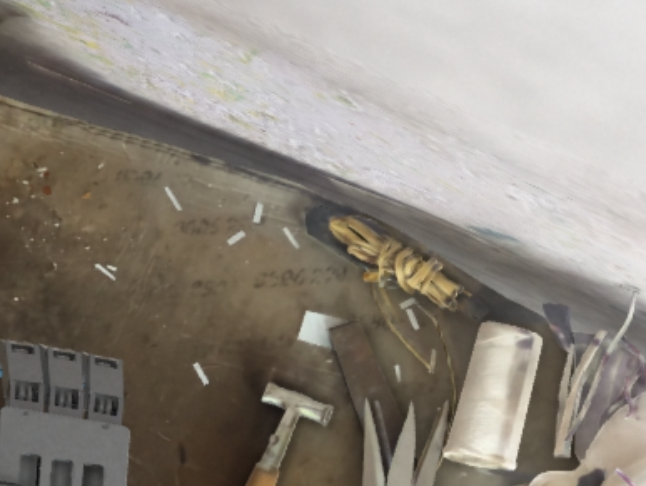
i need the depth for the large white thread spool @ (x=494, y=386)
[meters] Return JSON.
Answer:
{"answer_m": 3.85}
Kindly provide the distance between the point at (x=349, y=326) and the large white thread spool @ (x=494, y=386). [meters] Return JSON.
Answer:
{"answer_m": 0.14}
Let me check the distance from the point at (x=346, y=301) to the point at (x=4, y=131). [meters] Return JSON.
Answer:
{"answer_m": 0.31}
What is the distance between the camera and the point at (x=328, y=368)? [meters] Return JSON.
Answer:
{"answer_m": 3.91}
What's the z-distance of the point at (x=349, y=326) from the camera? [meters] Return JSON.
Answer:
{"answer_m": 3.91}
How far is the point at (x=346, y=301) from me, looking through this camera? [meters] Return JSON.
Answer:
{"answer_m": 3.92}
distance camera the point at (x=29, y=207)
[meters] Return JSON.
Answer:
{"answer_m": 3.95}
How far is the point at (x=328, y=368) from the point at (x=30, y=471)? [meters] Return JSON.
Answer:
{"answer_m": 0.35}
